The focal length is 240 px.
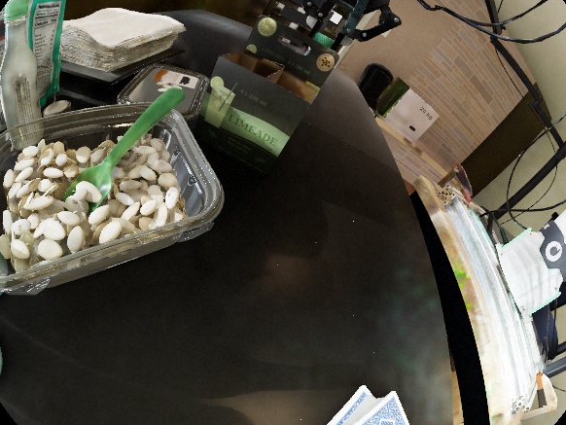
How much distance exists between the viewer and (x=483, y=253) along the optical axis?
333mm

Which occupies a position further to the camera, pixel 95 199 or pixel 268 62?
pixel 268 62

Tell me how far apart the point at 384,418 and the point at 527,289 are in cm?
35.6

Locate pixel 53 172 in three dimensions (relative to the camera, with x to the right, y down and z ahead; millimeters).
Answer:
(-170, -28, 116)

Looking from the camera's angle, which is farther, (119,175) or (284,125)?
(284,125)

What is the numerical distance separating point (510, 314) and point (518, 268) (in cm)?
8.4

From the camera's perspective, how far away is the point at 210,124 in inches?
10.39

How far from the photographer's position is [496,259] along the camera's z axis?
352mm

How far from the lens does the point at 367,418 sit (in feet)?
0.468

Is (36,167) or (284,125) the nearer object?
(36,167)

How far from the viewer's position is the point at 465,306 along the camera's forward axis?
0.321m

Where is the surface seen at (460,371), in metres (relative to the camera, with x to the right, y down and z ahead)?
(0.319, 0.290, 0.278)

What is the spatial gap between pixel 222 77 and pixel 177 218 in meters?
0.160

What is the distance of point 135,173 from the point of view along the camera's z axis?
16.8cm

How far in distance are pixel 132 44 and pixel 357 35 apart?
286 mm

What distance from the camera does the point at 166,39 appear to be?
300mm

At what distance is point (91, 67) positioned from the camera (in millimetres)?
213
